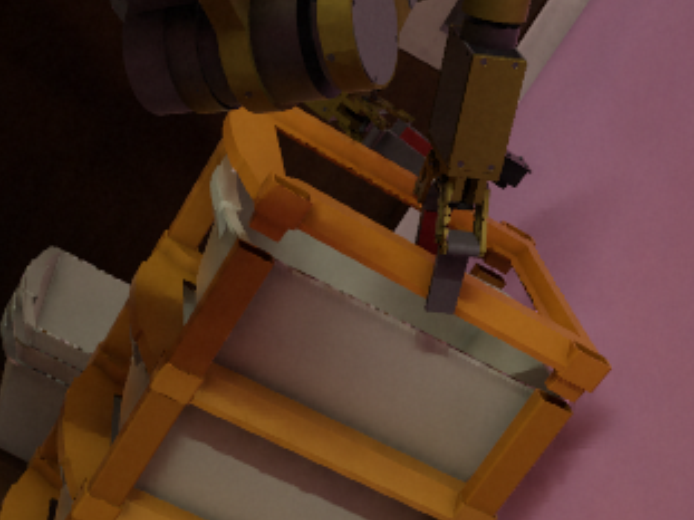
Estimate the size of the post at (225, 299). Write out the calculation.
Actual span ≈ 11.7 cm
Opposite edges: (183, 370), (257, 247)
Span in pixels = √((257 − 183)² + (370 − 247)²) = 144 px
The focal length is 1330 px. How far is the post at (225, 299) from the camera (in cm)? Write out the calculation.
Distance = focal length × actual span ÷ span in pixels = 1330 × 11.7 ÷ 144 = 108.1 cm
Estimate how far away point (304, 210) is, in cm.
102.9
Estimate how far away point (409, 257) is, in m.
1.060
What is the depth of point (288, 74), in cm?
73.5
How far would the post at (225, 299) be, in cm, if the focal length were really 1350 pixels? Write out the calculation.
Distance = focal length × actual span ÷ span in pixels = 1350 × 11.7 ÷ 144 = 109.7 cm
